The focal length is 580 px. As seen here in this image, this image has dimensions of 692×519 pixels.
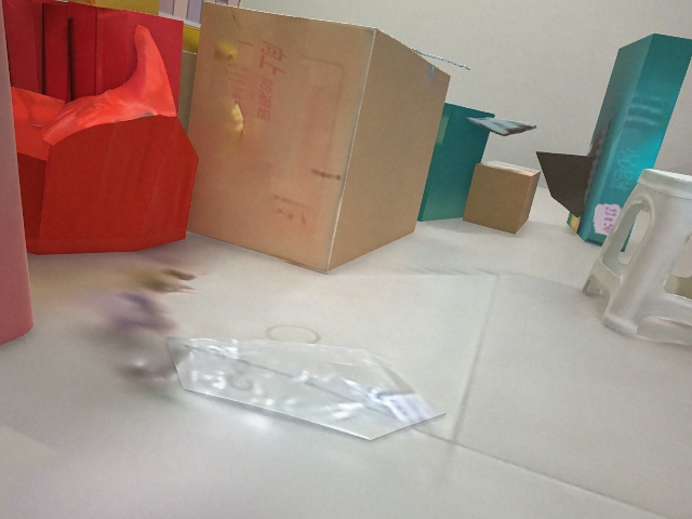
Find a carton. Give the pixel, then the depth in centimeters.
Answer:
(508,209), 177.1 centimeters

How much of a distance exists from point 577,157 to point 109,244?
5.473 feet

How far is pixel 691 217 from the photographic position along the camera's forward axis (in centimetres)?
98.4

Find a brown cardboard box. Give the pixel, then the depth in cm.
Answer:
[305, 155], 98.9 cm

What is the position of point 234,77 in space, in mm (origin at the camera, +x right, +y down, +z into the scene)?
(-192, -312, 1000)

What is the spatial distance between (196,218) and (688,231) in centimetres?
85.7

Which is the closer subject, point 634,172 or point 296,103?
point 296,103

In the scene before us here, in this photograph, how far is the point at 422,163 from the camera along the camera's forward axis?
1.41 meters

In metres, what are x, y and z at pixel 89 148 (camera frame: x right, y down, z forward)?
(-0.342, -0.147, 0.775)

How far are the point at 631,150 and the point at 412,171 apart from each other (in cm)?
83.9

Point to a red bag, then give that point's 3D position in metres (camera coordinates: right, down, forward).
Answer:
[112,133], at (-0.310, -0.168, 0.775)

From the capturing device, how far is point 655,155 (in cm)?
176.3

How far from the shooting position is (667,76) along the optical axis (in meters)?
1.71

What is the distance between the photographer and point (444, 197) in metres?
1.74

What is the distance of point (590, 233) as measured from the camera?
6.097 ft

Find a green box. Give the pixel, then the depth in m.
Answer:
(646, 121), 1.747 m

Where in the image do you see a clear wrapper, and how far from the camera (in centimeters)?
(314, 397), 59.3 centimeters

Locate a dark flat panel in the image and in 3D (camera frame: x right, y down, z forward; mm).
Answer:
(569, 174), at (780, -297, 2051)

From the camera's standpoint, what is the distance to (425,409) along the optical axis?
0.62 m

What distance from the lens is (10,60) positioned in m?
0.92

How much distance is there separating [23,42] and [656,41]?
5.346 ft

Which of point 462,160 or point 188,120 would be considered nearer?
point 188,120

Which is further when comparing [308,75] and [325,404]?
[308,75]
